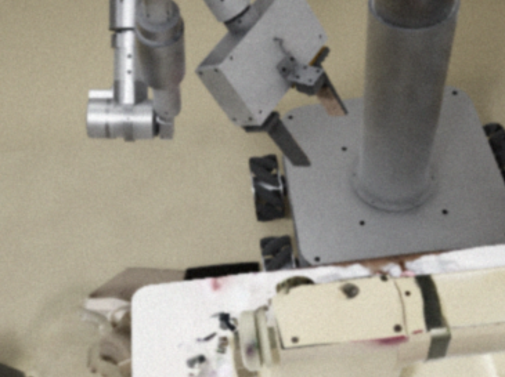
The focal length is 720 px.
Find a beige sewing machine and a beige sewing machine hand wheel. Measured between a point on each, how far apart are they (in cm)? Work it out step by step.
Beige sewing machine: at (482, 341), depth ≈ 82.7 cm
Beige sewing machine hand wheel: at (251, 345), depth ≈ 85.7 cm
Difference across the image ≈ 26.3 cm
Depth difference = 85.7 - 82.7 = 3.0 cm
Distance = sqrt(difference across the image^2 + depth difference^2) = sqrt(26.3^2 + 3.0^2) = 26.5 cm
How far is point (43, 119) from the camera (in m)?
2.438
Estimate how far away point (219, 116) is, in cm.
231.4
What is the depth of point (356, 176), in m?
1.723
